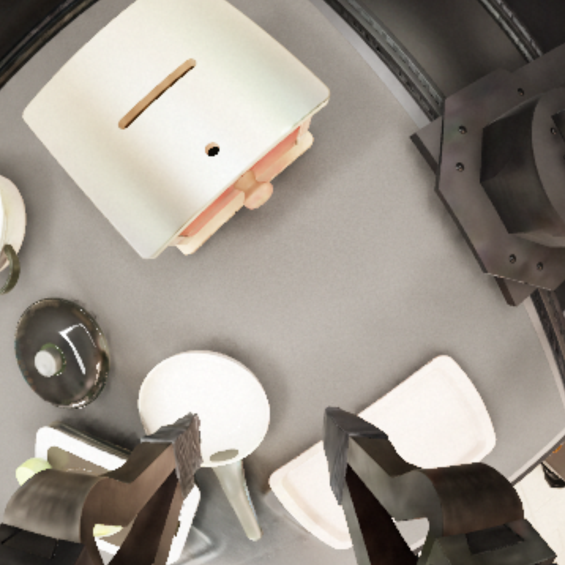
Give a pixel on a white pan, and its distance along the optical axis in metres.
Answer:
(196, 389), 0.321 metres

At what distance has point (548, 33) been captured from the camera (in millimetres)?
301

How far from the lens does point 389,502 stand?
67mm

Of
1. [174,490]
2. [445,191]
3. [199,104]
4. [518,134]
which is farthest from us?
[445,191]

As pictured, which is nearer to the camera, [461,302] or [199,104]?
[199,104]

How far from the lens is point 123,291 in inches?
12.37

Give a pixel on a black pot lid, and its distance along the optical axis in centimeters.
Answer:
(52, 332), 29.6 centimeters

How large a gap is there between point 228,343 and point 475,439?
0.935 ft

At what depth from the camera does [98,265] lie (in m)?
0.311

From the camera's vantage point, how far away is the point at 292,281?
31.8 cm

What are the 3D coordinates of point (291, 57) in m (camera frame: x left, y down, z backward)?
(-0.006, -0.135, -0.194)

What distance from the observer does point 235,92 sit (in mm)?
195

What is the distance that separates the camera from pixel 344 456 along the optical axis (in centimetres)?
9.7

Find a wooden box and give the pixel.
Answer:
(179,123)

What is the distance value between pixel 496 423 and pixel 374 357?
0.577 ft

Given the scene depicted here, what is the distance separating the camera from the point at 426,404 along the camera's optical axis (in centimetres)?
33.1

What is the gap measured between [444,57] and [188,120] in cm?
27.7

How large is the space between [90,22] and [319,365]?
1.392 feet

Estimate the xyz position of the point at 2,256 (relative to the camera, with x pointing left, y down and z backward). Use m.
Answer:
(0.254, -0.030, -0.267)

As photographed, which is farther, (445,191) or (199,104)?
(445,191)
